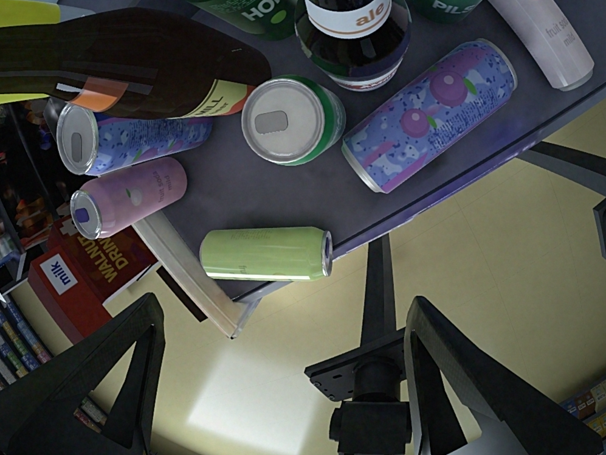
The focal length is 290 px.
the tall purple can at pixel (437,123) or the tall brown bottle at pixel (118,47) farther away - the tall purple can
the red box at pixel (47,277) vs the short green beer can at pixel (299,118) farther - the red box
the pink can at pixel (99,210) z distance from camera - 21.3 centimeters
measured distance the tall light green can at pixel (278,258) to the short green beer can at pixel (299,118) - 15.1 centimeters
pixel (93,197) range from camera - 21.2 centimeters
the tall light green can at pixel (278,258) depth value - 29.1 centimeters
